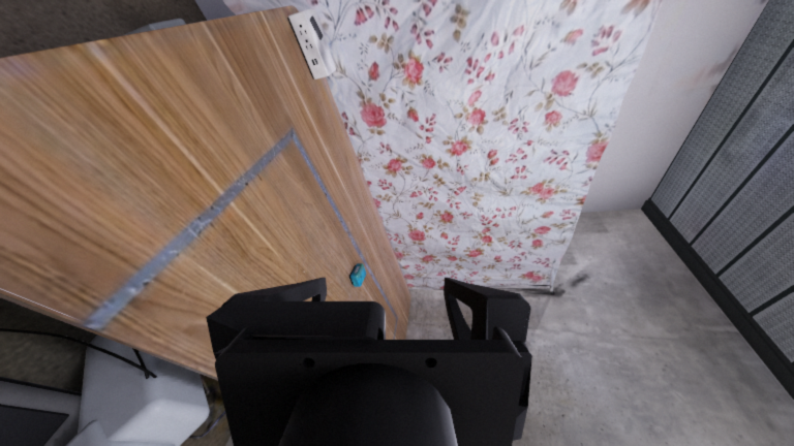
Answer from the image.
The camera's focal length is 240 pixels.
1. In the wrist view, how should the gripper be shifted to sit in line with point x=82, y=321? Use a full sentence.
Move 31.6 centimetres left and 7.0 centimetres down to align with point x=82, y=321.
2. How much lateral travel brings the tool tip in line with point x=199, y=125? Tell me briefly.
29.5 centimetres left to line up with point x=199, y=125.
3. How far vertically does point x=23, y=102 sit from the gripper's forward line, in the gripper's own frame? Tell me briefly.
Target offset 14.3 centimetres up.
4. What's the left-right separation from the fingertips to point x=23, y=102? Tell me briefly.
Best guess: 33.7 centimetres left.
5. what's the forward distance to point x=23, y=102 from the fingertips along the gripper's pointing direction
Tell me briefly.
Something like 8.0 centimetres.
